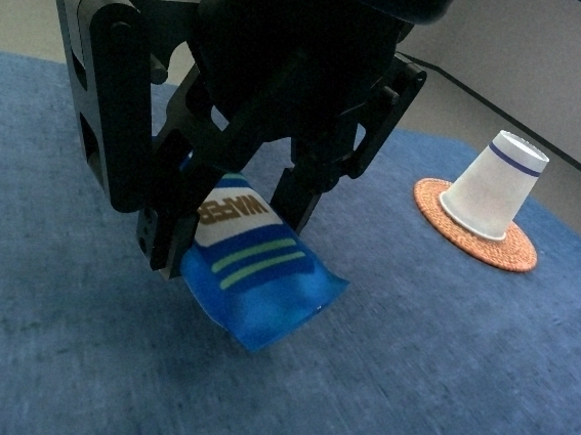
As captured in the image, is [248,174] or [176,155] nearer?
[176,155]

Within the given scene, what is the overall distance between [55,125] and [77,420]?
0.215 m

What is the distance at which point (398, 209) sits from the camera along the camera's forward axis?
1.239 feet

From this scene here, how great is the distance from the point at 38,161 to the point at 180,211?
0.174 meters

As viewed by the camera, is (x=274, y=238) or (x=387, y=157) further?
(x=387, y=157)

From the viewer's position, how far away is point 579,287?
39.2 centimetres

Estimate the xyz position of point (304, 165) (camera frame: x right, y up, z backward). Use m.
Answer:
(0.007, 0.025, -0.181)

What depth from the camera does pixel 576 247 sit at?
0.483 meters

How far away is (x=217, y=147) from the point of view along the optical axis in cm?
11.9

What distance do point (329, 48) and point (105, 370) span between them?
0.157 meters

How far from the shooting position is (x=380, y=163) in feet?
1.491

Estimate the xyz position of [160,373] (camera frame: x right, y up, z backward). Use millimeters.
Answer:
(-58, -70, -173)

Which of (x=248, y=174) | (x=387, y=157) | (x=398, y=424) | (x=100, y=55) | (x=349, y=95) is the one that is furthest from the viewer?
(x=387, y=157)

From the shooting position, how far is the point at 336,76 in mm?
129

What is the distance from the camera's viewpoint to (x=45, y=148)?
0.860ft

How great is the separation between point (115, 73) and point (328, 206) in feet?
0.843

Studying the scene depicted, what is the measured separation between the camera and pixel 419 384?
0.709 ft
